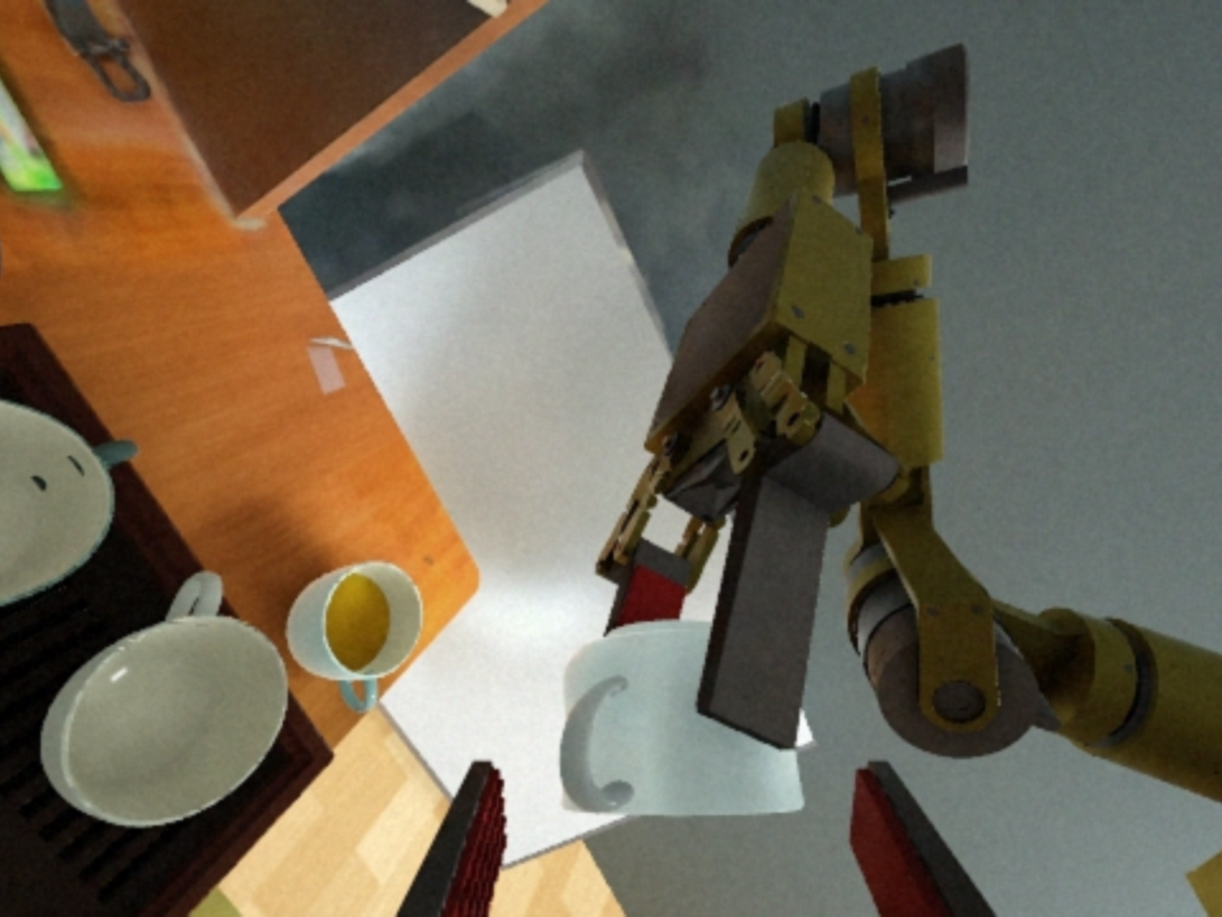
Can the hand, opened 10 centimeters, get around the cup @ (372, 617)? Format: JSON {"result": true}
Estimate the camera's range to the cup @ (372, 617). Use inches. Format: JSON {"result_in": 12.8}
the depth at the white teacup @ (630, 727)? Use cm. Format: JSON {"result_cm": 12.0}
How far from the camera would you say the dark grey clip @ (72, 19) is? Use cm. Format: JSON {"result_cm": 27.4}
